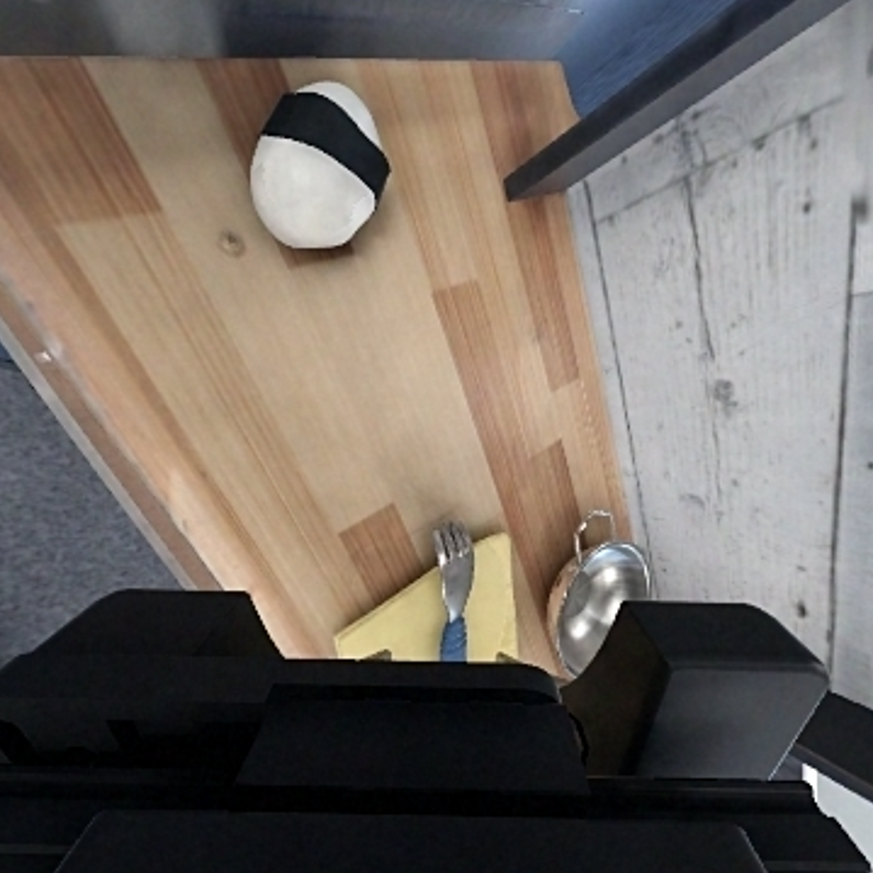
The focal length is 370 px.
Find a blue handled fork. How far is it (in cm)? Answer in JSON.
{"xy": [455, 635], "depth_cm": 19.2}
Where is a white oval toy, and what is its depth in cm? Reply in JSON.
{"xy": [322, 203], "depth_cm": 12.5}
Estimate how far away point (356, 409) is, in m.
0.17
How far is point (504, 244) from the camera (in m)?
0.20
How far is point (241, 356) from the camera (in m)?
0.14
